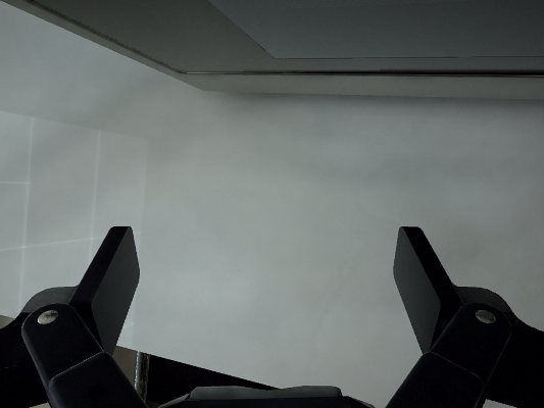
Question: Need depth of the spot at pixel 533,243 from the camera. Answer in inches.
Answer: ~12.7 inches

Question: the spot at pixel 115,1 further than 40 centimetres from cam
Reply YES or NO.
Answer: NO

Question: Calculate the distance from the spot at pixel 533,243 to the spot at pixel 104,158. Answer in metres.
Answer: ~0.396 metres

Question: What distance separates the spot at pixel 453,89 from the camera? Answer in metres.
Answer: ~0.293 metres

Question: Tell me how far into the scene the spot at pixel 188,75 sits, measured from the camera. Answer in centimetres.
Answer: ~32.8 centimetres

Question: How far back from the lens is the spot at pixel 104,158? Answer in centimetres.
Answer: ~45.1 centimetres

